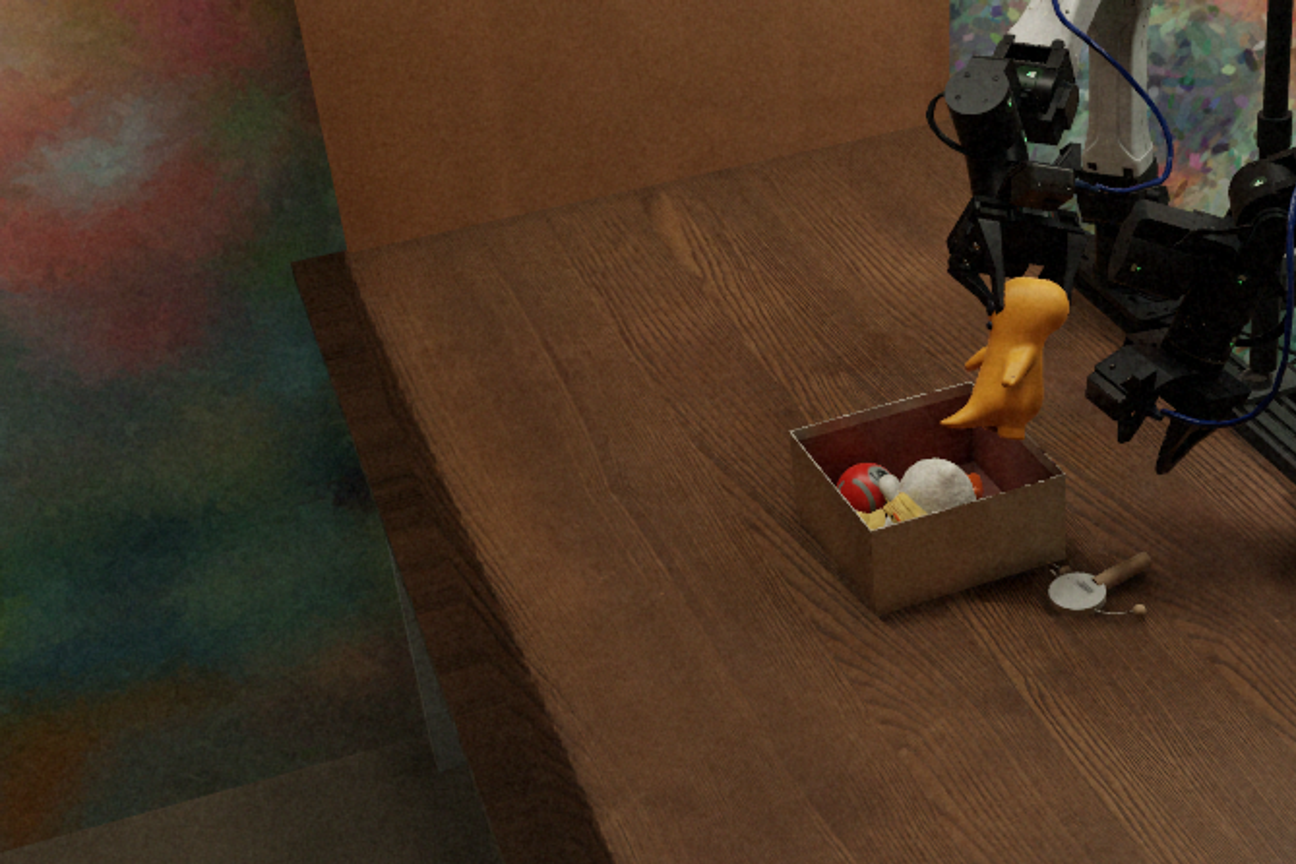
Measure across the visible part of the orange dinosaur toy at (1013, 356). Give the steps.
Real span ≈ 13.7 cm
Opposite edges: (984, 429), (1045, 279)
Span in the image = √((1045 − 984)² + (429 − 279)²) = 162 px
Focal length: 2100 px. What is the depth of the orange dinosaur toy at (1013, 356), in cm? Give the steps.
Depth = focal length × real span / span in the image = 2100 × 13.7 / 162 = 177.6 cm
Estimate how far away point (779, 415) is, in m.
2.16
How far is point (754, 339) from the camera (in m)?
2.30
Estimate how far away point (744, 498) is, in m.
2.03
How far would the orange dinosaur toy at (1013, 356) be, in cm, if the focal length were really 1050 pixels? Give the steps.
Depth = focal length × real span / span in the image = 1050 × 13.7 / 162 = 88.8 cm
